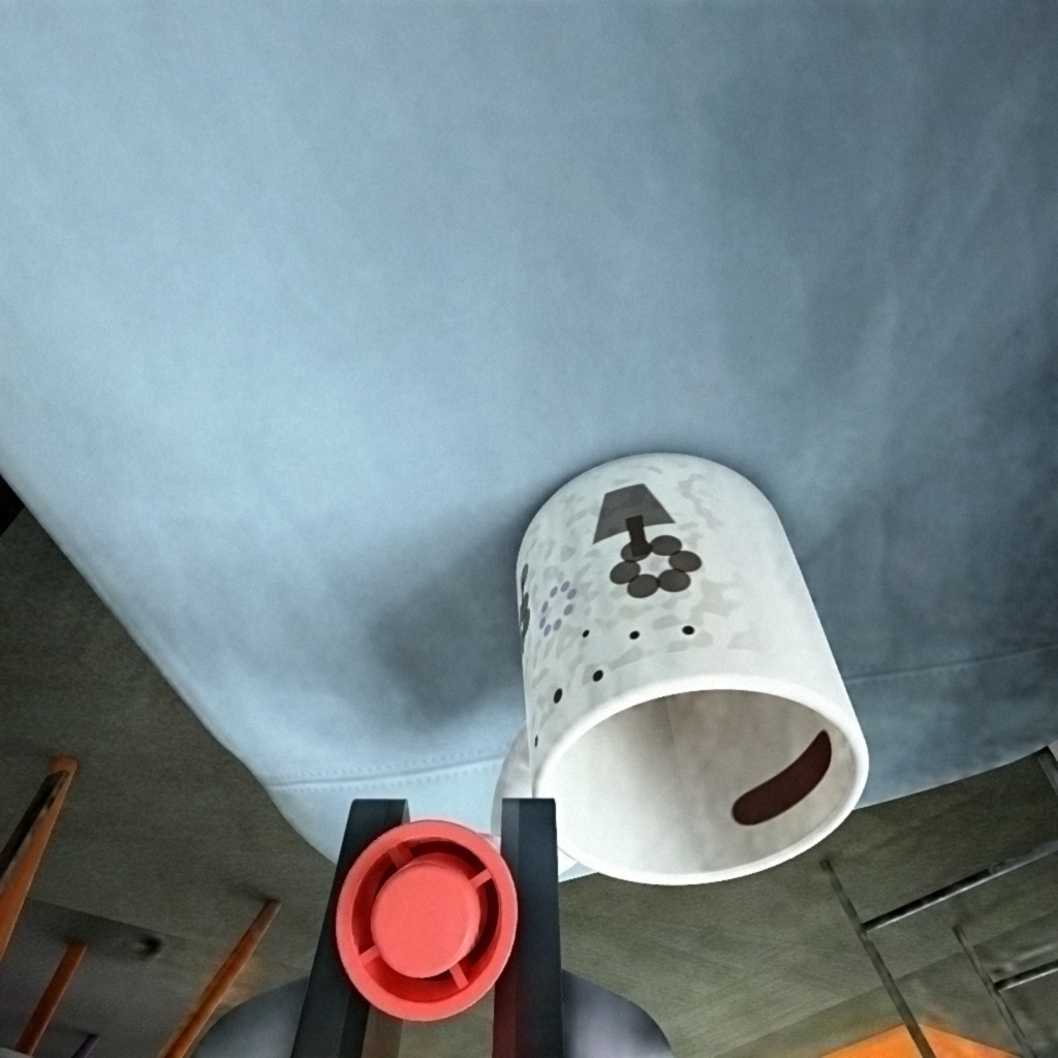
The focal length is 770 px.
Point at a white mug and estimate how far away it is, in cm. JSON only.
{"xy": [689, 567], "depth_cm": 21.1}
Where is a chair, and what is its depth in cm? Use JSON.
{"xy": [973, 881], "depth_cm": 135.9}
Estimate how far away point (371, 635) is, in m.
0.308
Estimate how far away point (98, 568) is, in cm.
30.1
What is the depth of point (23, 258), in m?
0.217
